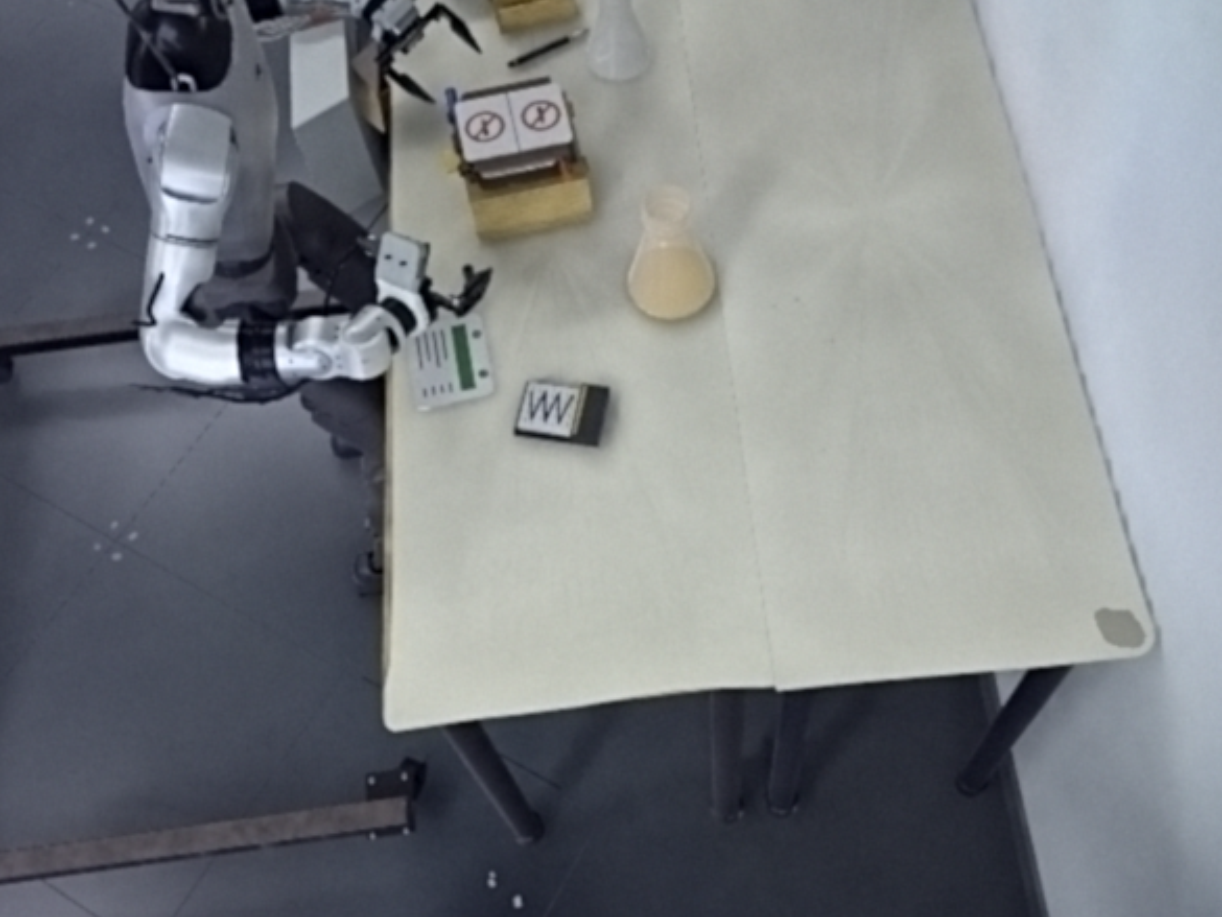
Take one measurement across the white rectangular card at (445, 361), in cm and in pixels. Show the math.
Physical size ≈ 9.4 cm
Opposite edges: (409, 369), (488, 353)
Apparent size = √((488 − 409)² + (369 − 353)²) = 81 px
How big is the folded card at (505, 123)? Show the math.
Physical size ≈ 12.8 cm
Opposite edges: (459, 133), (565, 111)
Apparent size = √((565 − 459)² + (133 − 111)²) = 108 px
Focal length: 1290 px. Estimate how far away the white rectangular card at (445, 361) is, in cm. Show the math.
Depth = focal length × physical size / apparent size = 1290 × 9.4 / 81 = 149.7 cm
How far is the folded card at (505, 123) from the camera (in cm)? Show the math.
Depth = focal length × physical size / apparent size = 1290 × 12.8 / 108 = 152.9 cm
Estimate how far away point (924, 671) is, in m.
1.325
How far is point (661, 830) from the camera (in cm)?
202.1
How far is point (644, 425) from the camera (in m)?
1.473
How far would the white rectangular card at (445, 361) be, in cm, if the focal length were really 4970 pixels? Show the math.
Depth = focal length × physical size / apparent size = 4970 × 9.4 / 81 = 576.8 cm
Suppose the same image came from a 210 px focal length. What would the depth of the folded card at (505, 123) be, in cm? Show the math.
Depth = focal length × physical size / apparent size = 210 × 12.8 / 108 = 24.9 cm
